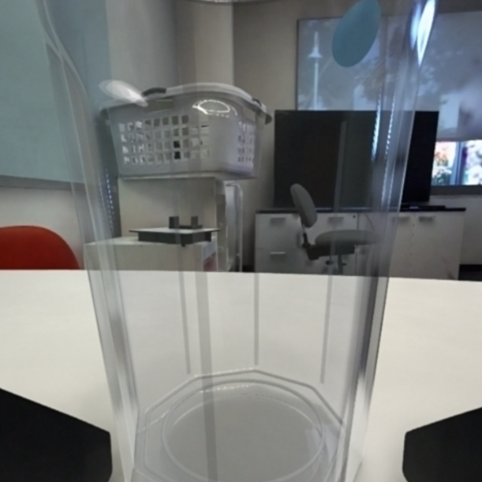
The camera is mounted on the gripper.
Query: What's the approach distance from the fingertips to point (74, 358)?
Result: around 8 centimetres
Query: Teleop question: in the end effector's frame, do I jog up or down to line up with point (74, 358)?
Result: down
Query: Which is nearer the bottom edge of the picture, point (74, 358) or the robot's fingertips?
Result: the robot's fingertips
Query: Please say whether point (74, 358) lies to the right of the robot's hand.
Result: no
